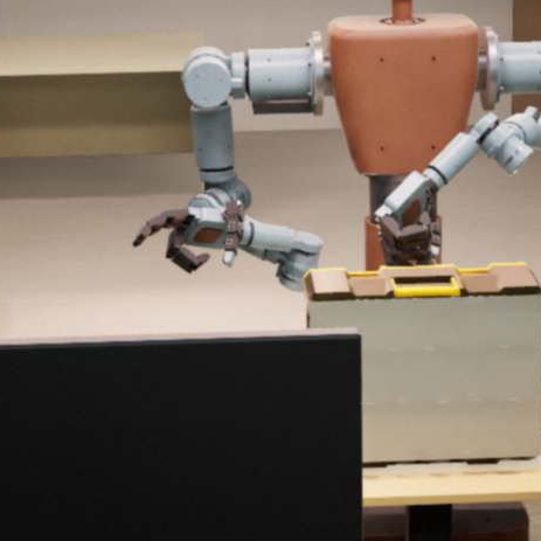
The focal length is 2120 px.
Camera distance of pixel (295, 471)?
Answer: Along the camera's viewing axis, pixel (295, 471) is 2.33 metres out.
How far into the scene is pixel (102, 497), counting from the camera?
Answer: Pixel (102, 497) sits 2.33 metres from the camera.
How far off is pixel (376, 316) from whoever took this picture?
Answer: Seen from the camera, pixel (376, 316) lies at a depth of 3.56 metres.
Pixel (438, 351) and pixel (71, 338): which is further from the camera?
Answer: In this photo, of pixel (438, 351) and pixel (71, 338), the more distant one is pixel (438, 351).
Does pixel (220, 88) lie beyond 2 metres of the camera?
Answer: yes
